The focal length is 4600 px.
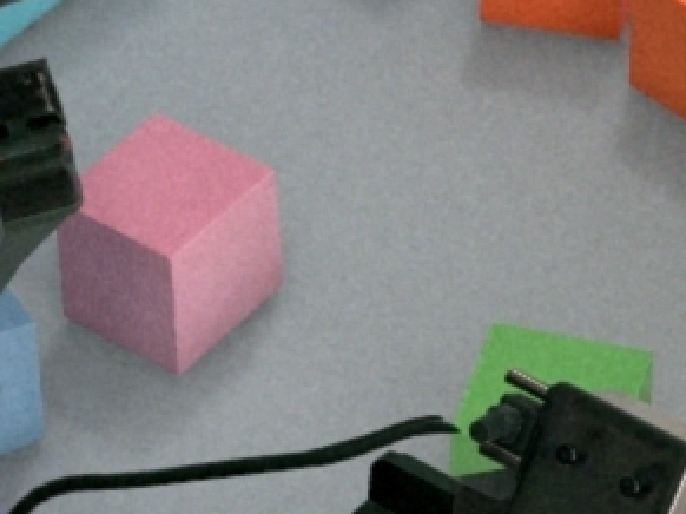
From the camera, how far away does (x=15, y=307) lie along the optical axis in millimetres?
1689

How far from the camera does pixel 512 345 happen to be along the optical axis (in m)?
1.667

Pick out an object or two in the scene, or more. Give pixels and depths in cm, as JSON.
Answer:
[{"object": "pink block", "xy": [154, 265], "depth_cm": 171.6}]

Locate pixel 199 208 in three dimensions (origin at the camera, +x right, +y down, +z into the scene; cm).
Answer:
(-5.4, -1.8, 172.6)

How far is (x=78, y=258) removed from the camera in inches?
68.68

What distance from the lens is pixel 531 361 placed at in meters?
1.661

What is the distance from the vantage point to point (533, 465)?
1.222 metres

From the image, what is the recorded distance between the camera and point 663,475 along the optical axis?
3.949 ft

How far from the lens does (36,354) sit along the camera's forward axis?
1.693m

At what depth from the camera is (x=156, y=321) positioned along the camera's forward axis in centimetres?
173.5
